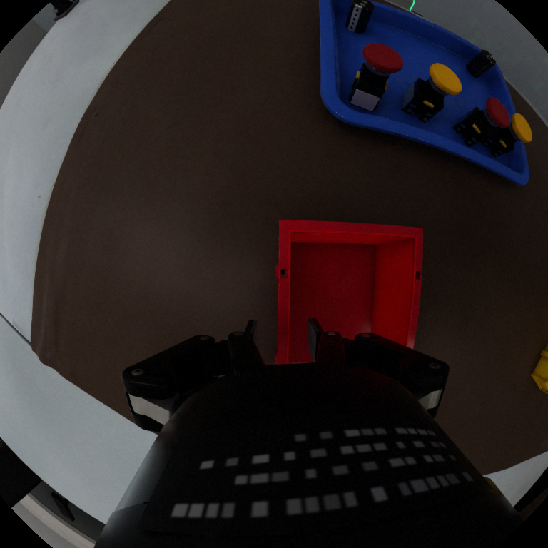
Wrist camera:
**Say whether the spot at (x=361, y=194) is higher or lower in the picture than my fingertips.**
Higher

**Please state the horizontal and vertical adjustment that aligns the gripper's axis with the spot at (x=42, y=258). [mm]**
Left: 345 mm, up: 59 mm

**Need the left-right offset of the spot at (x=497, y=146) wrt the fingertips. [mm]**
Right: 302 mm

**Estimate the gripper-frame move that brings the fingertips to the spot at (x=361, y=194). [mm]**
Right: 85 mm, up: 120 mm, forward: 66 mm

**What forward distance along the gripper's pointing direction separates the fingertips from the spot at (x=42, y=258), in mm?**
Approx. 68 mm

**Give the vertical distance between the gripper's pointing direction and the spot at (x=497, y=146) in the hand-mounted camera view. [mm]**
Up: 215 mm

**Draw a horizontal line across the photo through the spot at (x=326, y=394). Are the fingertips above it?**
Yes

